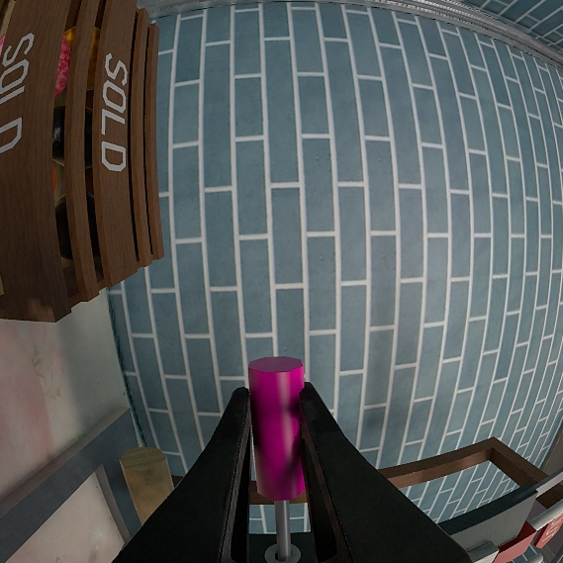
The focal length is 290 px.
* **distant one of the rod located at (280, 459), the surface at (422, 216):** surface at (422, 216)
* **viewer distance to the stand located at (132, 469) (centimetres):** 8
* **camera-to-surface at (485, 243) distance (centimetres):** 35
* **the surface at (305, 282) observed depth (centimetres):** 36
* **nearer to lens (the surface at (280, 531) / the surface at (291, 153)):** surface at (280, 531)
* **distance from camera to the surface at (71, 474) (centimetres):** 18
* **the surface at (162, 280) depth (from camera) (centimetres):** 36
